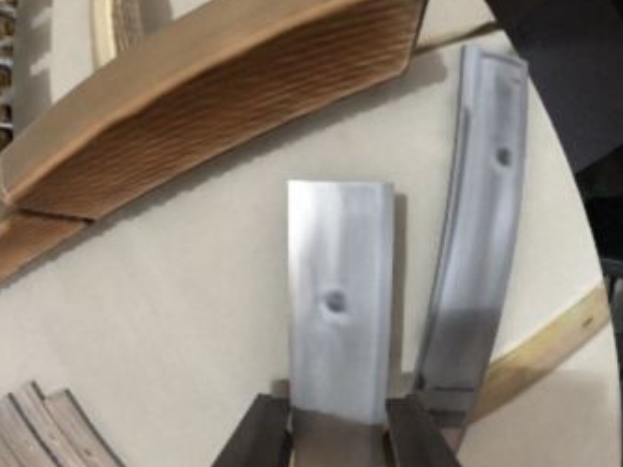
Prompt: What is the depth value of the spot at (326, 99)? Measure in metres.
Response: 0.12 metres.

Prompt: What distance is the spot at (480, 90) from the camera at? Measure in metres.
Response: 0.12 metres.

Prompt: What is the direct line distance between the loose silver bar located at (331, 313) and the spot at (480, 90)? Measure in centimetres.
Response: 11 centimetres.

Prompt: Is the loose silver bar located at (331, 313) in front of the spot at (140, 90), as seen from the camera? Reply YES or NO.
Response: NO.

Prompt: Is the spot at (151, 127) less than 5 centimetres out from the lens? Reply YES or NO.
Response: NO.

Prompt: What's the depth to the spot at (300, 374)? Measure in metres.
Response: 0.11 metres.

